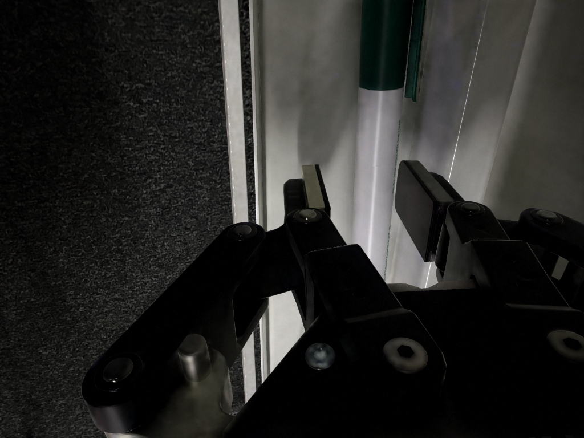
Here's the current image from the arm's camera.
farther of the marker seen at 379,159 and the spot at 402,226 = spot at 402,226
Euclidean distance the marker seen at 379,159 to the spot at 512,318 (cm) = 10.1
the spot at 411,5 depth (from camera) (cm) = 13.7
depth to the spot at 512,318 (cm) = 6.9
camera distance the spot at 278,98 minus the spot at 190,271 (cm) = 5.8
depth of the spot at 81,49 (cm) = 67.5
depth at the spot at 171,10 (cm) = 69.3
